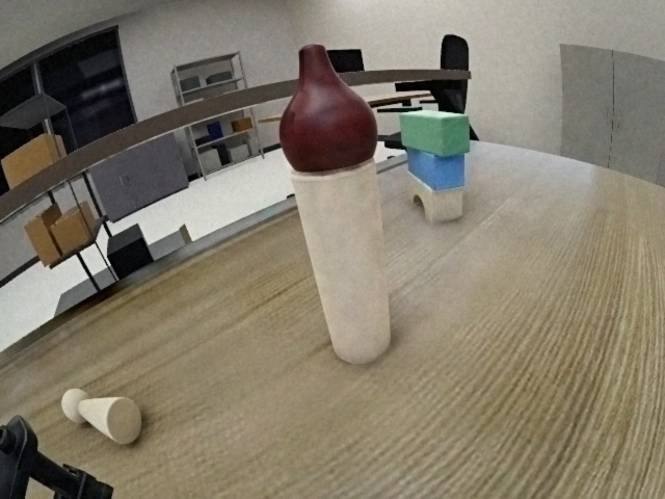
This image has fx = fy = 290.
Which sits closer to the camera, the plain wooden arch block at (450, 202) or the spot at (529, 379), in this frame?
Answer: spot at (529, 379)
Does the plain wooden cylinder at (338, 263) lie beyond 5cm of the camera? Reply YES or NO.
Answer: YES
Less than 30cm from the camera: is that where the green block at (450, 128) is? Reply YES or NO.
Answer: YES
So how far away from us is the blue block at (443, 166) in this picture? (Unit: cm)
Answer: 20.4
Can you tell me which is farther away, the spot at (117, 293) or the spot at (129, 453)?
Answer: spot at (117, 293)
